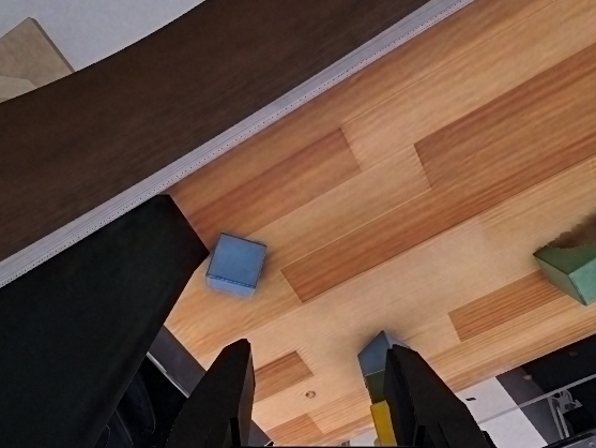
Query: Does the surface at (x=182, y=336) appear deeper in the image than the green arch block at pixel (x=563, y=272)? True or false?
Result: true
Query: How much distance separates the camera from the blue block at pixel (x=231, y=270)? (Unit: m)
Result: Around 0.174 m.
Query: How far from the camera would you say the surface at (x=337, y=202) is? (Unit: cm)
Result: Estimated at 17.9 cm.
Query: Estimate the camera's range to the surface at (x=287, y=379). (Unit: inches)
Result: The surface at (x=287, y=379) sits about 8.8 in away.
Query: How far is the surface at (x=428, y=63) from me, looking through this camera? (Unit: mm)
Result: About 156 mm.
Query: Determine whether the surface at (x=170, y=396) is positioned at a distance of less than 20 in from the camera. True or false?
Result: true
